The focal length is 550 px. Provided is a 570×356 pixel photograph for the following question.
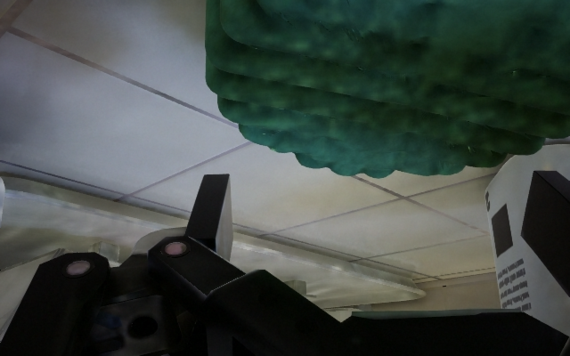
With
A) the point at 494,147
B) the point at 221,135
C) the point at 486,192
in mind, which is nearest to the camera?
the point at 494,147

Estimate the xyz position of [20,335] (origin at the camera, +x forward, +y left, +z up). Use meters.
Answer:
(0.090, 0.043, -0.026)

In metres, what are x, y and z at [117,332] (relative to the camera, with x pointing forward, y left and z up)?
(0.109, 0.033, -0.031)

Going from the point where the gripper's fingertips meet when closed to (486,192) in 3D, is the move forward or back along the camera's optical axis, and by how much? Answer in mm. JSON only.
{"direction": "forward", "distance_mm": 122}

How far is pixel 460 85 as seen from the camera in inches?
4.69

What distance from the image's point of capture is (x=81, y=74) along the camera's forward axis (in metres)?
0.194

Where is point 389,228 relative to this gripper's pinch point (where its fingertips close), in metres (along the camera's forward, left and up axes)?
(0.206, -0.044, -0.032)

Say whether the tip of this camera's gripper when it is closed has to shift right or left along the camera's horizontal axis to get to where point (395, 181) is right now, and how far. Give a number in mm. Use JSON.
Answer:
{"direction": "right", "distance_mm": 32}

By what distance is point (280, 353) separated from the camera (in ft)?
0.267

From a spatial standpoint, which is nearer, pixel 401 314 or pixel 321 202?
pixel 401 314

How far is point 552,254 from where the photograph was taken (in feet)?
0.472

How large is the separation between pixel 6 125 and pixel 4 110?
14 millimetres

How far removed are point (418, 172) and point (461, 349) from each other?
3.15 inches

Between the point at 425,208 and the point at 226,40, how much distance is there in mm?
252

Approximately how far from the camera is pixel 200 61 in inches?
7.34

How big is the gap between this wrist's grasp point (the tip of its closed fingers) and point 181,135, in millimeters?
103

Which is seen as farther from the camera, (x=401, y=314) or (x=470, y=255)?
(x=470, y=255)

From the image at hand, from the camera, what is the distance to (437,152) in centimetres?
15.1

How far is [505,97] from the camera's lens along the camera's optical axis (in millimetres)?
123

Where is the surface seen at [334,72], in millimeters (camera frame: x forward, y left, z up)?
(117, -11, 23)

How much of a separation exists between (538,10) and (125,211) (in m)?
0.269

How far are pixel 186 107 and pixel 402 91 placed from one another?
0.377 feet

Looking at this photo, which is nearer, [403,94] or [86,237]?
[403,94]

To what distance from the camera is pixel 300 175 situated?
28.5 centimetres

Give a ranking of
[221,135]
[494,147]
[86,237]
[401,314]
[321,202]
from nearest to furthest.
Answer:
[401,314] → [494,147] → [221,135] → [321,202] → [86,237]

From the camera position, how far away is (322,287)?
0.550 metres

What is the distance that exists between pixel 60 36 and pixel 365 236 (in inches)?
10.72
